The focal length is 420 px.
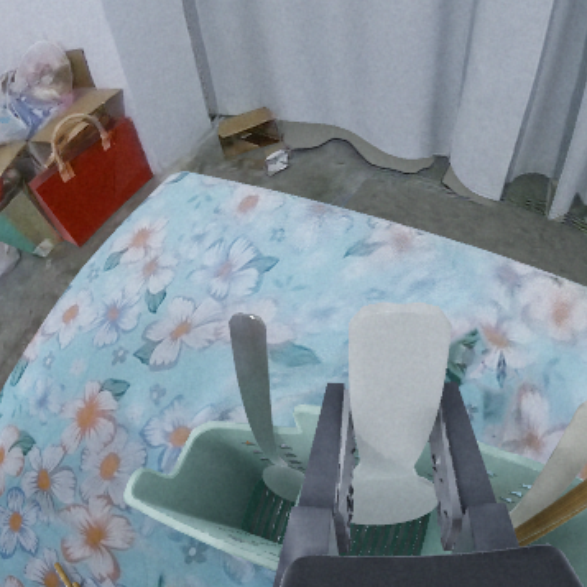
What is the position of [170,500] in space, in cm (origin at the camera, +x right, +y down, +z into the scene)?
(-6.1, 9.4, 17.2)

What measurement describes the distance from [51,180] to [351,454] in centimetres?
129.1

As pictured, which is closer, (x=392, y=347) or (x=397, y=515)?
(x=392, y=347)

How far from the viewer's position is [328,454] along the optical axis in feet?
0.274

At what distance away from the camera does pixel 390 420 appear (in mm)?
89

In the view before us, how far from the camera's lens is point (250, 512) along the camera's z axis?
264mm

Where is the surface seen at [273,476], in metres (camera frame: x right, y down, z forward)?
(-0.016, 0.114, 0.246)

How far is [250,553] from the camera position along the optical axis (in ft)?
0.410

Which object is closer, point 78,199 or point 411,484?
point 411,484

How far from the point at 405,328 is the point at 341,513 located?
0.124ft

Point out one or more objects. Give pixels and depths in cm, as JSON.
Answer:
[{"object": "beige spoon", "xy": [551, 477], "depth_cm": 11.7}, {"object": "large white spoon", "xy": [390, 339], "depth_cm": 7.7}, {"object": "red gift bag", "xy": [96, 176], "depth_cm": 120.4}, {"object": "translucent plastic bag", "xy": [48, 60], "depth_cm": 104.2}]

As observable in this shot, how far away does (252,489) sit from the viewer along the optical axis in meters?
0.268

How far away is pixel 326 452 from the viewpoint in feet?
0.275

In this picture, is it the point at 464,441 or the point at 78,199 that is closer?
the point at 464,441

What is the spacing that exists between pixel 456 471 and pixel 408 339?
0.029m

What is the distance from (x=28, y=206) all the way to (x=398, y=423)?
4.637ft

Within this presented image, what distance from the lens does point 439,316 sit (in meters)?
0.074

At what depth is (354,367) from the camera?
0.082 m
